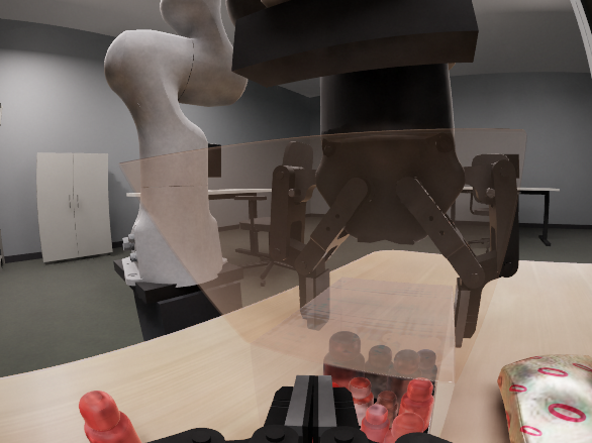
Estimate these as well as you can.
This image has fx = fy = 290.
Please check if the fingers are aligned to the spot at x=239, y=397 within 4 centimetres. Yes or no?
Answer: No.
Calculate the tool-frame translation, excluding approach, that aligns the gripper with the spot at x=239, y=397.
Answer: 5.7 centimetres left, 5.5 centimetres down.
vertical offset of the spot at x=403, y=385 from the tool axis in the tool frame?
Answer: 2.9 centimetres down.
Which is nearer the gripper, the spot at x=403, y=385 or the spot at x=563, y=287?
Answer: The spot at x=403, y=385.
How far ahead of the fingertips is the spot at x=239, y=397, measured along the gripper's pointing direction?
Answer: 8.6 centimetres.
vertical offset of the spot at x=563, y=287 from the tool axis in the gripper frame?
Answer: 2.4 centimetres down.
